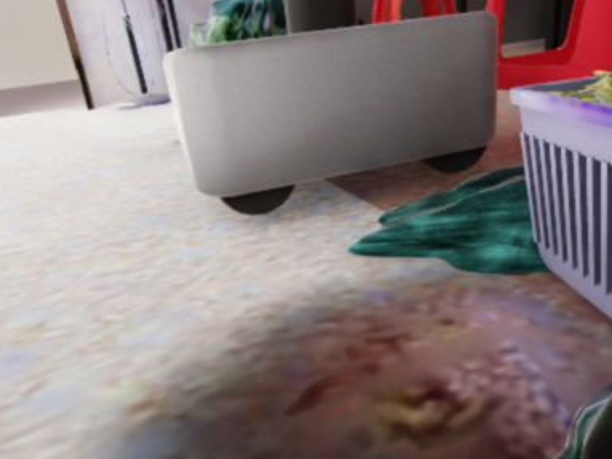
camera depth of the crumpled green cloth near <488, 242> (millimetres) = 559
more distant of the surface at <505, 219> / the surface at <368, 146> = surface at <368, 146>
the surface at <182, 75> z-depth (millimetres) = 662
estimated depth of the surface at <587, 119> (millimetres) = 369
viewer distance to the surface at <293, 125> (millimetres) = 703
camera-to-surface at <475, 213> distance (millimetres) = 592
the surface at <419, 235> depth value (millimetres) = 589
